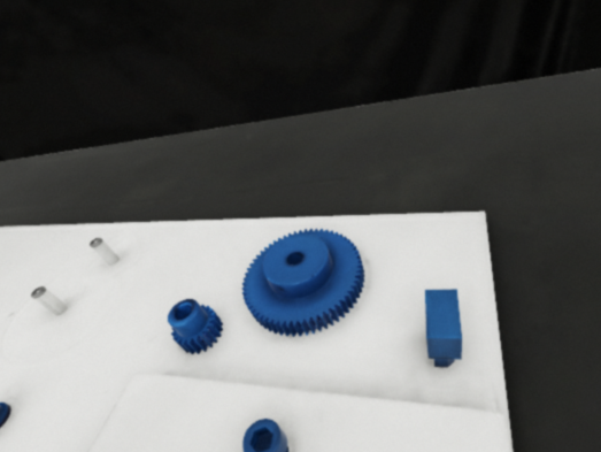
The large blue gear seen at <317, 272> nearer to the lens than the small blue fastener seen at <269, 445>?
no
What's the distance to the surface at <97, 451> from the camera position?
149 millimetres
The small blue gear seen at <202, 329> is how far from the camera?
181 millimetres
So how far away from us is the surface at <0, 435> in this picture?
185 millimetres
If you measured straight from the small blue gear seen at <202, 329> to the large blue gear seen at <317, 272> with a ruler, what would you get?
61 millimetres
